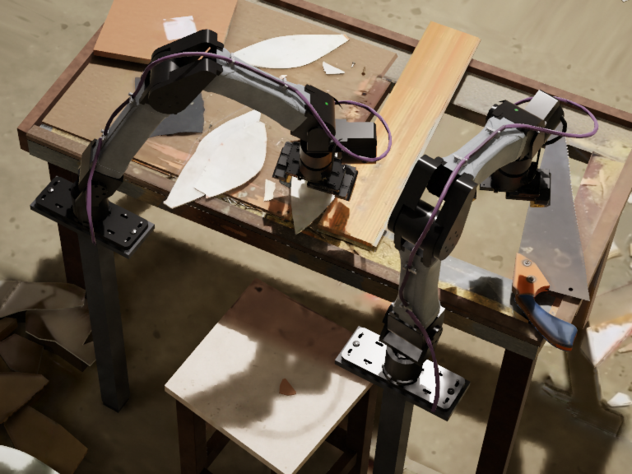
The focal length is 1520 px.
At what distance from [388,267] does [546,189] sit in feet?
1.046

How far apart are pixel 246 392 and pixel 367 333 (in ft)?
0.908

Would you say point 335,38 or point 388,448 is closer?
point 388,448

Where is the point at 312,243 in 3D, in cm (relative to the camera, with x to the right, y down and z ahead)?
(-0.6, 1.1, 265.0)

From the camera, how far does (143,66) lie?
2911mm

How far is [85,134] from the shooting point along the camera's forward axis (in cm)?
280.0

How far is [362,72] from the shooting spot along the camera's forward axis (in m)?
2.922

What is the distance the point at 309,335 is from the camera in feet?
9.007

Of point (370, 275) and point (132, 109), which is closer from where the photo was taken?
point (132, 109)

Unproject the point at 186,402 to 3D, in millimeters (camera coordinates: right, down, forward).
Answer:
(-226, 289, 2655)

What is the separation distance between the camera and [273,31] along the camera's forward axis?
2980 millimetres

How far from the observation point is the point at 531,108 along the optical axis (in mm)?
2378

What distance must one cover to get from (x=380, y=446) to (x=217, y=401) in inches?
11.64

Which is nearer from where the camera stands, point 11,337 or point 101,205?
point 101,205

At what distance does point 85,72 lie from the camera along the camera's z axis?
2.895 metres

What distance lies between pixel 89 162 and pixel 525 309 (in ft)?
2.528

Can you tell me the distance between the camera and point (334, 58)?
115.77 inches

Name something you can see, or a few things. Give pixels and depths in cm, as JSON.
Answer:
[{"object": "white petal cutout", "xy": [268, 57], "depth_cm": 293.3}, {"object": "stool", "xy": [230, 392], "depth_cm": 266.5}, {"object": "hand saw", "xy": [552, 261], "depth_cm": 263.6}]
